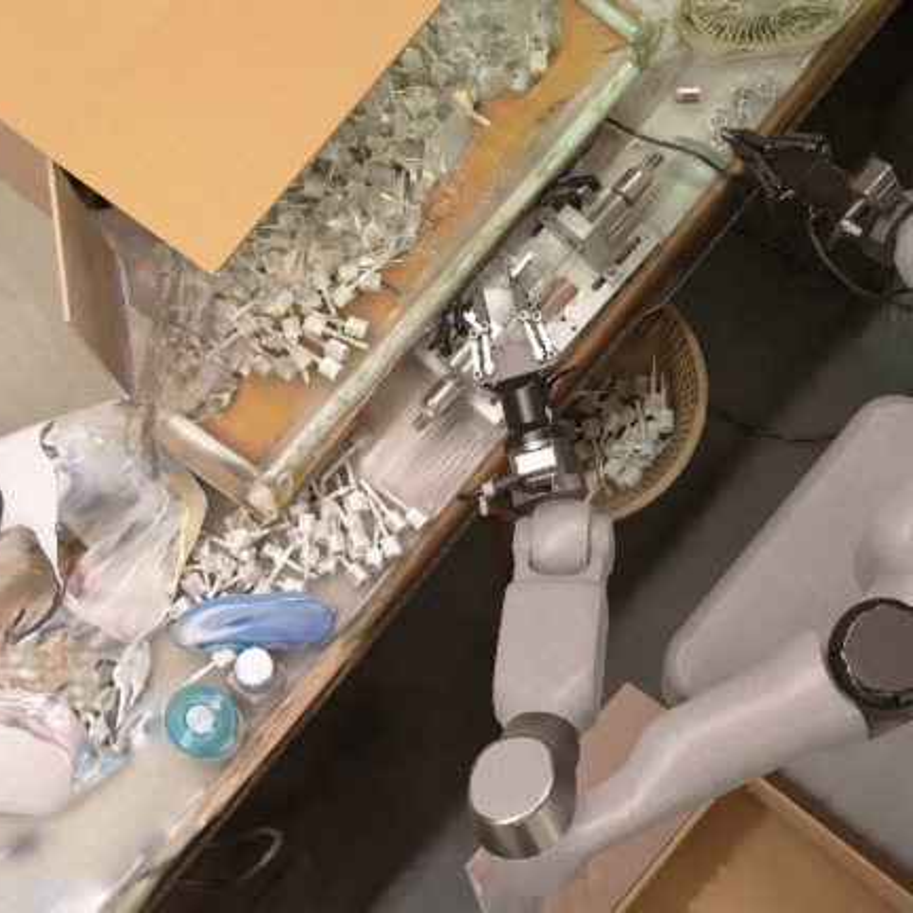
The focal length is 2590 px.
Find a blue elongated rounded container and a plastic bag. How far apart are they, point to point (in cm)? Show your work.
Blue elongated rounded container: at (277, 628), depth ≈ 280.2 cm
Plastic bag: at (102, 533), depth ≈ 279.9 cm
Difference in the image plane ≈ 21.6 cm
Depth difference = 280.2 - 279.9 = 0.3 cm
Total distance = √(difference in the image plane² + depth difference²) = √(21.6² + 0.3²) = 21.6 cm
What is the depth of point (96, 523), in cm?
279.3
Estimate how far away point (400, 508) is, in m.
2.854
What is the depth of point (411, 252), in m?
2.805
